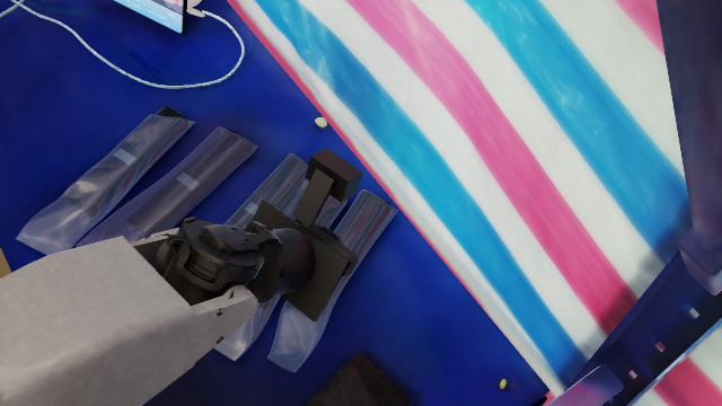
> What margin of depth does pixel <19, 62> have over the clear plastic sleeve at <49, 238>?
15.6 centimeters
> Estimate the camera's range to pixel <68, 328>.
43.9 centimeters
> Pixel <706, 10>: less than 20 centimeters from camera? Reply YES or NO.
YES
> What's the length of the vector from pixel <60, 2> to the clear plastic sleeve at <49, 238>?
39.4 centimeters
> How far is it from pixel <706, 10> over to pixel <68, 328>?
41.6 centimeters
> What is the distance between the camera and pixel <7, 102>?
92.1 centimeters
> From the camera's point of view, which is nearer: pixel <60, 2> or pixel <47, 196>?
Pixel <47, 196>
